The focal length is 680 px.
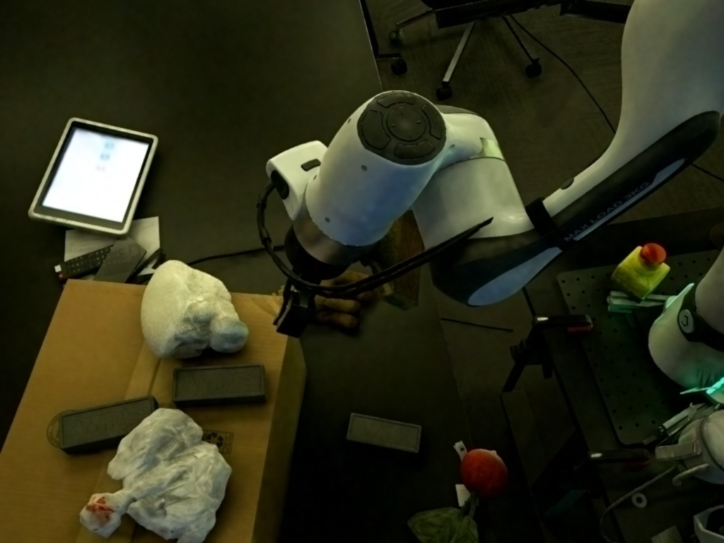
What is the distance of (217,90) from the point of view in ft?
5.42

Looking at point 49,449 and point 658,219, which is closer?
point 49,449

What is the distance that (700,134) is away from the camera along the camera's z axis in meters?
0.49

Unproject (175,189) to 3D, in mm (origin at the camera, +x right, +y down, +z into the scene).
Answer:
(-410, -180, 1485)

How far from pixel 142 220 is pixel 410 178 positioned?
3.399ft

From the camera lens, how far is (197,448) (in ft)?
2.85

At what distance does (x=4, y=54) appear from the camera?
67.89 inches

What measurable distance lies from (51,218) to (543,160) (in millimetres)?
1748

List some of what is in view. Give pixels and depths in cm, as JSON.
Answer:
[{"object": "white knotted plastic bag", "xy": [159, 497], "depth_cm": 82.6}, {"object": "tablet", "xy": [84, 162], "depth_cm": 143.8}, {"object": "grey long block", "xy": [383, 437], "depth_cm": 115.5}, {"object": "yellow stop switch", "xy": [634, 269], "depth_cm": 107.2}, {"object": "white rounded appliance", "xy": [702, 465], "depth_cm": 81.4}]

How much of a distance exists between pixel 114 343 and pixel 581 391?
715 millimetres

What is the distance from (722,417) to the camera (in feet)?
2.67

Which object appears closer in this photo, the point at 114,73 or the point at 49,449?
the point at 49,449

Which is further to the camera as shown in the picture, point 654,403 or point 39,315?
point 39,315

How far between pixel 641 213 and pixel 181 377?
1915mm

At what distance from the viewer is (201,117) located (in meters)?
1.60

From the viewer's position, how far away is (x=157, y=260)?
4.528 feet

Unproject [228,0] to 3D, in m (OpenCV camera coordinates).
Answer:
(-0.365, -0.738, 1.839)

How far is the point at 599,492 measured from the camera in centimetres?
110.5
